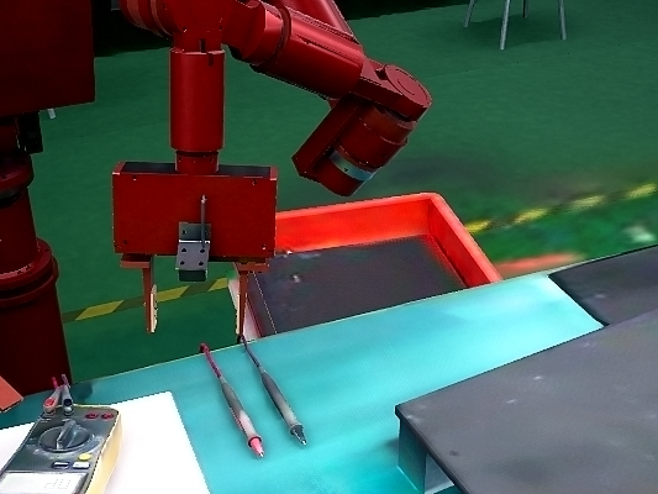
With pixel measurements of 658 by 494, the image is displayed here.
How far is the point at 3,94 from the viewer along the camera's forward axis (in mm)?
1215

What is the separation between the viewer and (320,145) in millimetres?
1074

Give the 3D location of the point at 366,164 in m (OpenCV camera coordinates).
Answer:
(0.039, -0.087, 1.086)

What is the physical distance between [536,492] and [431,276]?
85.6 cm

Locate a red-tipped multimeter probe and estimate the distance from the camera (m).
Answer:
(229, 393), 1.080 m

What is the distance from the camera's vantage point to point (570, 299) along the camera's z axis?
4.089 ft

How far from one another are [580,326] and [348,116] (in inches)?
15.24

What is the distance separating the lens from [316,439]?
103.7 cm

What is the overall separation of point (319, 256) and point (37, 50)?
2.296 ft

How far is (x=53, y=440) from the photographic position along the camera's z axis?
3.147ft

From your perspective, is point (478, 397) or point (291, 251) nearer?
point (478, 397)

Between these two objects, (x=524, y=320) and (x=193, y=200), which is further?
(x=524, y=320)

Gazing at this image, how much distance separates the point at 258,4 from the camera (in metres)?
0.925

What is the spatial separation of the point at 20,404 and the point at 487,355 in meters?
0.512

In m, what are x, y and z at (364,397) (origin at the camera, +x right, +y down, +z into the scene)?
(0.038, 0.160, 1.093)

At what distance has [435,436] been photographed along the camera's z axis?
3.010 ft

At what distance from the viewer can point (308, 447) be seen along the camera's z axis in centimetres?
102.6

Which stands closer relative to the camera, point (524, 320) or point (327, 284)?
point (524, 320)
